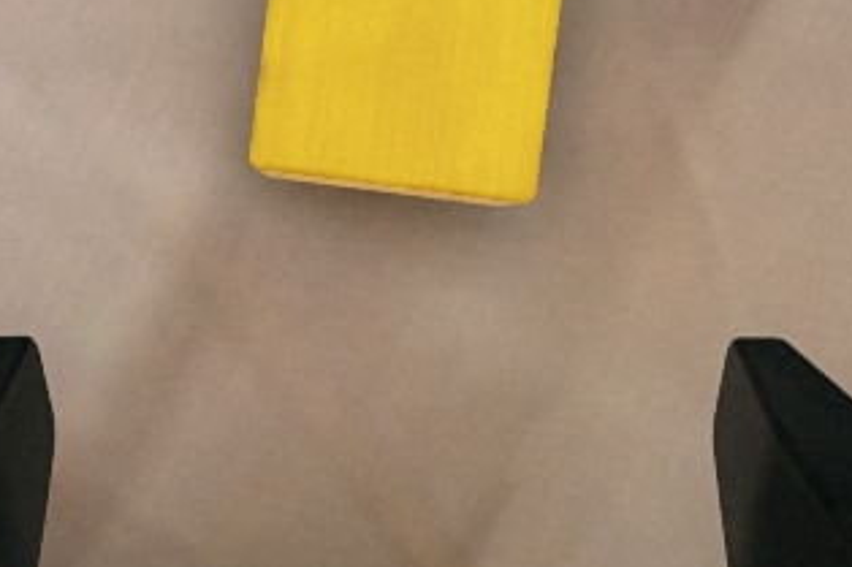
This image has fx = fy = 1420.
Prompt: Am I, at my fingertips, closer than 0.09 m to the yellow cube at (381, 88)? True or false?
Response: True

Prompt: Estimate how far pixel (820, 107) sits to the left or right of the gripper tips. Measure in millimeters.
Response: 55 mm to the right

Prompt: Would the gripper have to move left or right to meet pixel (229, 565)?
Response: Left

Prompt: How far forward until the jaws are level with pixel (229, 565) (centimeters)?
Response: 3.7 cm

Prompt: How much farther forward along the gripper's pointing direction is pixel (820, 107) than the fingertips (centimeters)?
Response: 7.0 cm

